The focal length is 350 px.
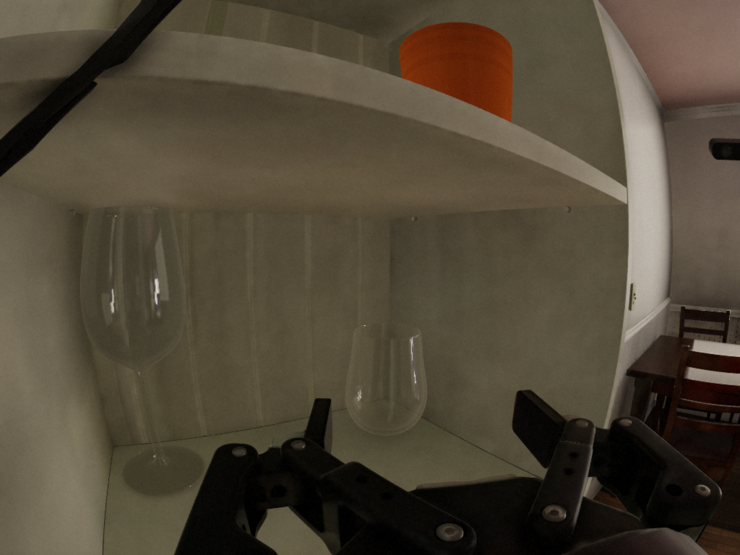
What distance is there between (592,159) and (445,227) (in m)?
0.168

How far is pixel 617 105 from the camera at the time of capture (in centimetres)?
18.7

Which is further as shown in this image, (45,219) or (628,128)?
(628,128)

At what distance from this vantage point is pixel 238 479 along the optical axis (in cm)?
8.0

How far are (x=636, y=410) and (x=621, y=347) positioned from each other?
167.1 cm

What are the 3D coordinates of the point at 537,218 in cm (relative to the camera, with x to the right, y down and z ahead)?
(13.6, -4.8, 26.0)

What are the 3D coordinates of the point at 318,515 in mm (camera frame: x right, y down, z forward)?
(-17, 76, 94)

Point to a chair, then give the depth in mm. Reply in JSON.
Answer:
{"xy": [702, 439], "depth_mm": 1009}

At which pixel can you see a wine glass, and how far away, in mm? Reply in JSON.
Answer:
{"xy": [147, 312], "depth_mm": 208}

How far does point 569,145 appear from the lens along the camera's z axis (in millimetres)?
227

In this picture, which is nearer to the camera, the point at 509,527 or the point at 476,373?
the point at 509,527

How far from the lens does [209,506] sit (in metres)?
0.066

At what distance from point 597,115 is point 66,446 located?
1.418 ft

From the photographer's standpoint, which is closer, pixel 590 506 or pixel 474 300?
pixel 590 506

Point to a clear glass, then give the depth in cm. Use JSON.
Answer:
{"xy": [374, 373], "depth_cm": 33.0}

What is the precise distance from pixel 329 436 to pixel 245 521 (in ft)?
0.190

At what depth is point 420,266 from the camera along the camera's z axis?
38.8 cm

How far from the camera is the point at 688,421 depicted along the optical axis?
951 mm

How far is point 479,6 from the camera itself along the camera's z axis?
0.901 ft

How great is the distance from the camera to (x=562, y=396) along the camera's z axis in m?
0.242
